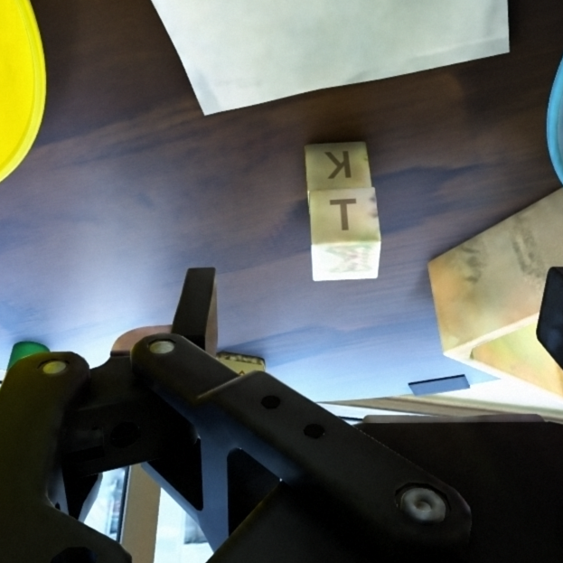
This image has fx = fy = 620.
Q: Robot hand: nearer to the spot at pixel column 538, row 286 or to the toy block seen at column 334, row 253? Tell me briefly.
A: The toy block seen at column 334, row 253 is closer.
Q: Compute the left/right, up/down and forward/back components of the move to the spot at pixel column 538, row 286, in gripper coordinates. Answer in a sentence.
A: Move the gripper 0.111 m right, 0.060 m down and 0.120 m forward.
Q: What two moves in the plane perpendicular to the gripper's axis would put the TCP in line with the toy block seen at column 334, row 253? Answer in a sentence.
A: It's 0.003 m right and 0.029 m down in the gripper's frame.
